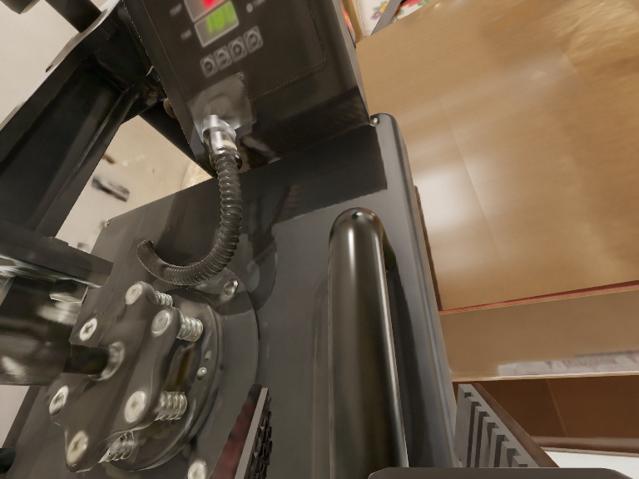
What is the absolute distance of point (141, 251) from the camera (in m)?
0.28

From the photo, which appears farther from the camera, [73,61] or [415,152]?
[415,152]

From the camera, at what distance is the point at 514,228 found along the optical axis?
0.22 metres

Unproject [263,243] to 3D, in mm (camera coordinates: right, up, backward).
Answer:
(-46, -3, -232)

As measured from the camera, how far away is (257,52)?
0.613 feet

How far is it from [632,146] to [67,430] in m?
0.42

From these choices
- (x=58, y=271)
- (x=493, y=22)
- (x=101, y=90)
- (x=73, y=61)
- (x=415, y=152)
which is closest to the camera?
(x=58, y=271)

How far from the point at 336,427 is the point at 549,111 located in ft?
0.97

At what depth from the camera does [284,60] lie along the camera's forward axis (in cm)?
18.4

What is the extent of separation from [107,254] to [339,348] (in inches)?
13.97

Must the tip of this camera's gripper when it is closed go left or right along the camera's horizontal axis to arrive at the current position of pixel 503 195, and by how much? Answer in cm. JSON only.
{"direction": "right", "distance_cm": 13.4}

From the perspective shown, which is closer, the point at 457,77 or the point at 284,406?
the point at 284,406

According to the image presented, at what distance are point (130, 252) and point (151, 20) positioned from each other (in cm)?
22.7

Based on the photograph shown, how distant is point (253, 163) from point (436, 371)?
190 mm

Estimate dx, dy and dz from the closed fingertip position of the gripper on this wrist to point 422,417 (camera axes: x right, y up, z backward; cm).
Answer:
(3.3, -2.5, -4.0)

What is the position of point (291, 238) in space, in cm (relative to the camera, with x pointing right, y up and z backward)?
(-2.2, 0.1, -22.1)

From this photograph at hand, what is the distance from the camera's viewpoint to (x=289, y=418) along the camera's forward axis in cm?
16.0

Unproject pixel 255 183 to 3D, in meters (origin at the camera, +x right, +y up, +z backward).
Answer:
(-0.062, 0.054, -0.274)

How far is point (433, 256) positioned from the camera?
0.23 metres

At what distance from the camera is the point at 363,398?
0.09m

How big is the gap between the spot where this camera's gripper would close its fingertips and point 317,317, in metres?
0.09

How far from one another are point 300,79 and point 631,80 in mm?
260

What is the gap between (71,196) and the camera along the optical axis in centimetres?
17.6

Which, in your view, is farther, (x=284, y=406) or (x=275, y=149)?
(x=275, y=149)

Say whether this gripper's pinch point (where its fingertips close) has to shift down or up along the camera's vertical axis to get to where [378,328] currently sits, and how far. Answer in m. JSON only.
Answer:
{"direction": "up", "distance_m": 0.027}

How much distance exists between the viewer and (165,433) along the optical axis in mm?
178

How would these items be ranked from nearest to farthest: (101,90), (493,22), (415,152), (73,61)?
(73,61), (101,90), (415,152), (493,22)
